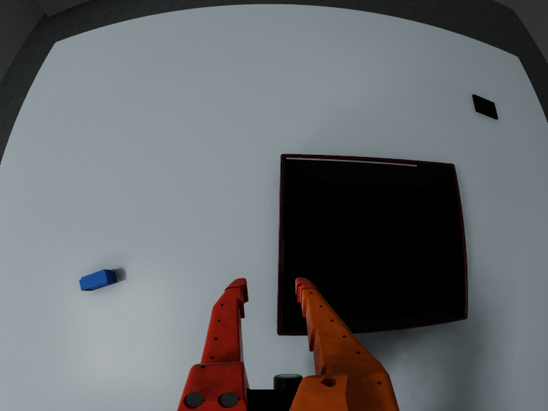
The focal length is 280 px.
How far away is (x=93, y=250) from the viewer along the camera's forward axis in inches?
8.39

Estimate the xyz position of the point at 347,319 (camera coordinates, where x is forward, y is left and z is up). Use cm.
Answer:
(19.1, -5.6, -8.6)

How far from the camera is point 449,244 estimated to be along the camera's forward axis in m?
0.176

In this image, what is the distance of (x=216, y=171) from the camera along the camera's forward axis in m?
0.230

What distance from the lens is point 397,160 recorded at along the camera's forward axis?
17.6 centimetres

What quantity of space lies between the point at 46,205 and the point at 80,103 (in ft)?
0.415

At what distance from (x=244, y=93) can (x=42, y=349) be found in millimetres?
340

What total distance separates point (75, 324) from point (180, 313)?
114 mm

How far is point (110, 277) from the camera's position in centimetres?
19.6

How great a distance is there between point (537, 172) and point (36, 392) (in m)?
0.640

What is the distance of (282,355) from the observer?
190 mm

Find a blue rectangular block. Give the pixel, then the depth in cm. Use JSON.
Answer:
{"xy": [97, 283], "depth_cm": 19.0}

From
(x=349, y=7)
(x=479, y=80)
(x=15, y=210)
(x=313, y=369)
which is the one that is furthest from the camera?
(x=349, y=7)

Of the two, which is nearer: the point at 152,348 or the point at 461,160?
the point at 152,348

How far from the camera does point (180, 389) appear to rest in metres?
0.182

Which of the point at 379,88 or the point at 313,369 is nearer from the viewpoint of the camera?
the point at 313,369

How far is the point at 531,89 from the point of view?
10.37 inches

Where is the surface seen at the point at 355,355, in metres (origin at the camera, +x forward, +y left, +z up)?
(0.086, -0.030, -0.054)
